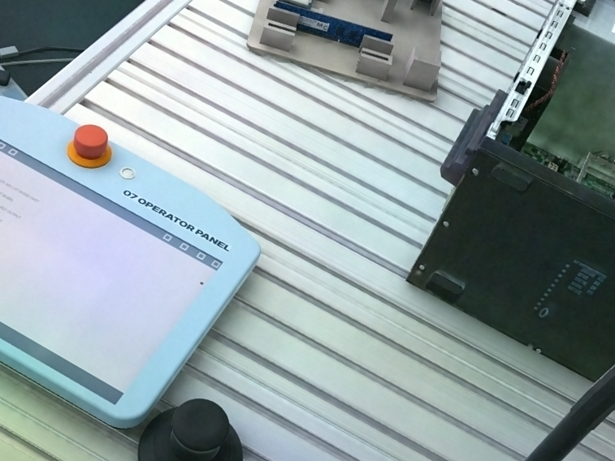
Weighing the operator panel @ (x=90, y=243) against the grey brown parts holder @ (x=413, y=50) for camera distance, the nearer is the operator panel.
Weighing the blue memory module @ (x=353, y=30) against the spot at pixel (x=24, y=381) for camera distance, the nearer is the spot at pixel (x=24, y=381).
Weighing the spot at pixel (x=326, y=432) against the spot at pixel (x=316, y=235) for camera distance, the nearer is the spot at pixel (x=326, y=432).
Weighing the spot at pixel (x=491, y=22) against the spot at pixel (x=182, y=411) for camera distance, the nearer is the spot at pixel (x=182, y=411).
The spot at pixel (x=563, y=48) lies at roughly 36.3 inches from the camera.
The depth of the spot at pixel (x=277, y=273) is 32.1 inches.
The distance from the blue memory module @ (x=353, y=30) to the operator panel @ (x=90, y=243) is 16.8 inches.
